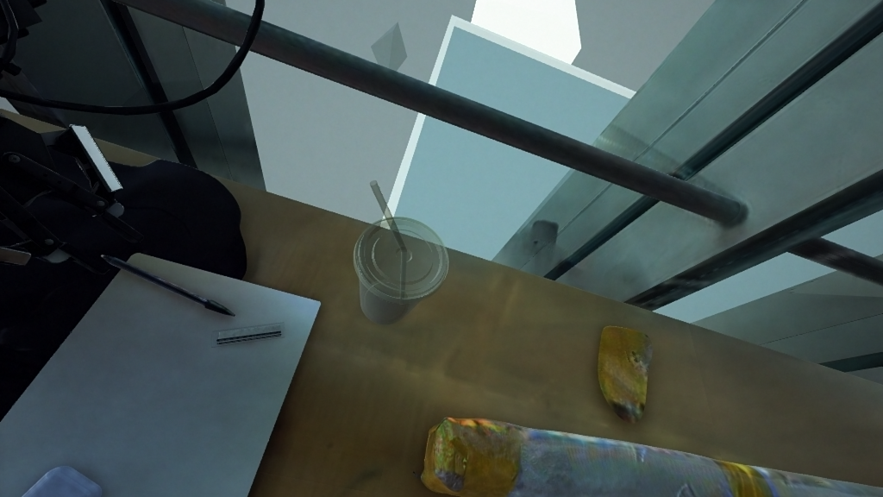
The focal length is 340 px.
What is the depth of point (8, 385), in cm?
28.5
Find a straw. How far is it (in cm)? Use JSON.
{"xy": [396, 233], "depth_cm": 31.9}
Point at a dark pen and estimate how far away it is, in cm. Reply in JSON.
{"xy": [127, 267], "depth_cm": 34.9}
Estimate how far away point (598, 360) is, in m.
0.48
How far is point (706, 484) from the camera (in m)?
0.38
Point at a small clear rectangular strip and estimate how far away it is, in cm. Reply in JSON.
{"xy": [235, 336], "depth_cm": 35.2}
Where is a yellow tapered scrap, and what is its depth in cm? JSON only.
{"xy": [626, 395], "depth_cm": 45.2}
